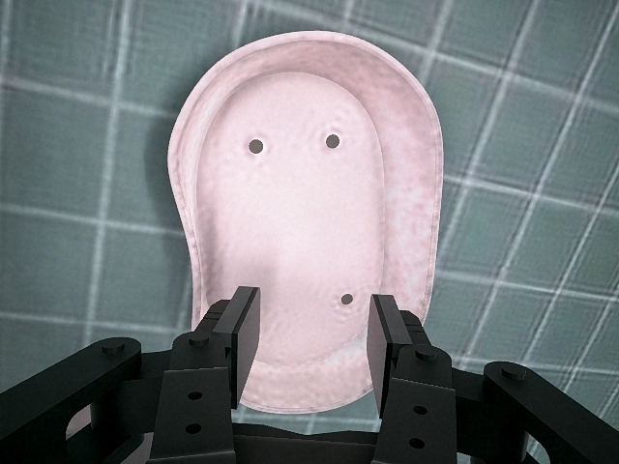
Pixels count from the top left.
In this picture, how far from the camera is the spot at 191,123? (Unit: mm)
~166 mm.
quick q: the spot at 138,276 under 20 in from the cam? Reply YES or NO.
YES.
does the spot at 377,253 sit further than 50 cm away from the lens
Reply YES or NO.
NO.
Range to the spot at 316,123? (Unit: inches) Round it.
~8 in.
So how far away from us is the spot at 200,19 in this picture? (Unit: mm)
~171 mm.
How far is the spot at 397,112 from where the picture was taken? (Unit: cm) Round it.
~19 cm.
